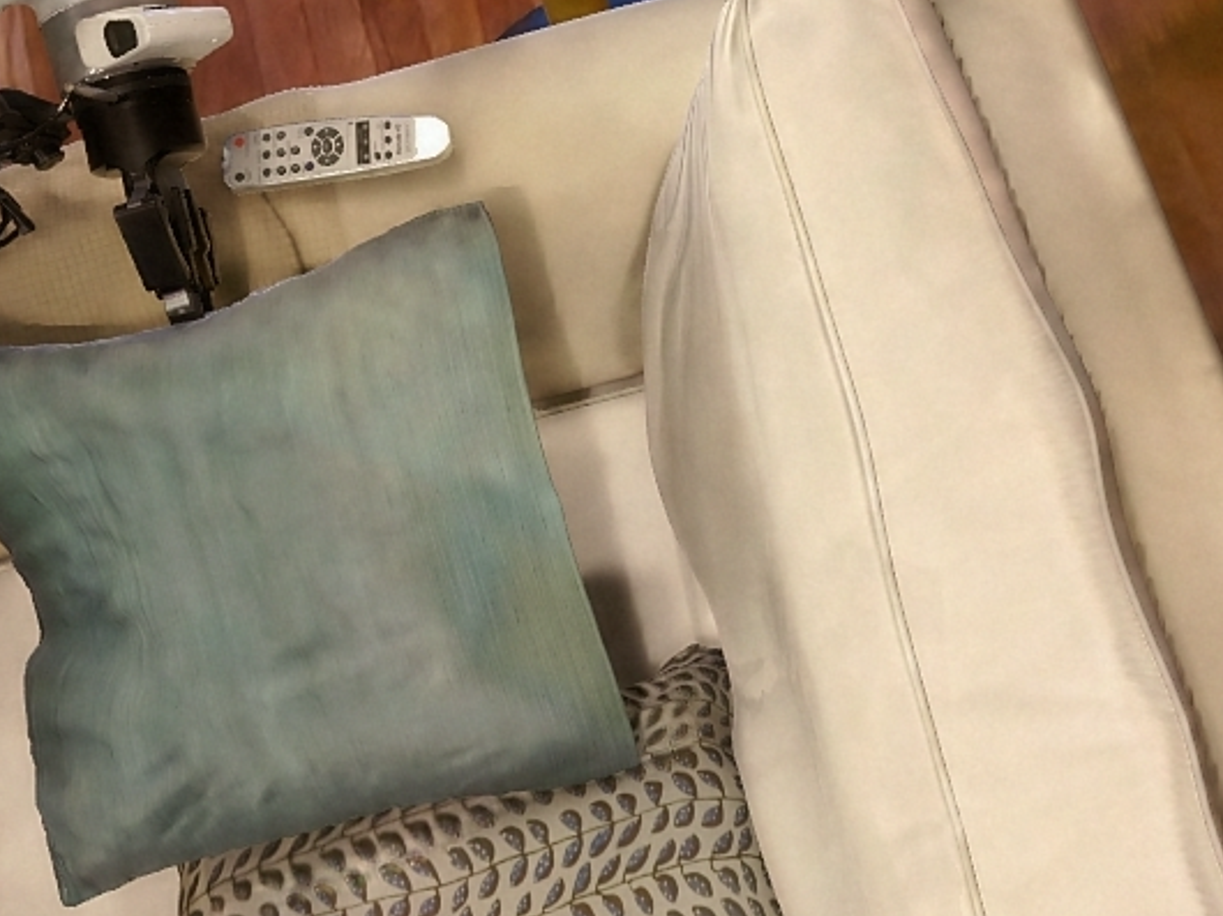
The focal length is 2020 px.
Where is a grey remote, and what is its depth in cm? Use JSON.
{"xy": [303, 144], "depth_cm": 146.7}
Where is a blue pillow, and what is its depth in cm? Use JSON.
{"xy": [227, 571], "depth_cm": 122.4}
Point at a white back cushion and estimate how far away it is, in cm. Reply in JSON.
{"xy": [988, 686], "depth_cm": 112.5}
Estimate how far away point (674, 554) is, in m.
1.549
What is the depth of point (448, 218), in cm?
128.4
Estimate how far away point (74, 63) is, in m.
1.263
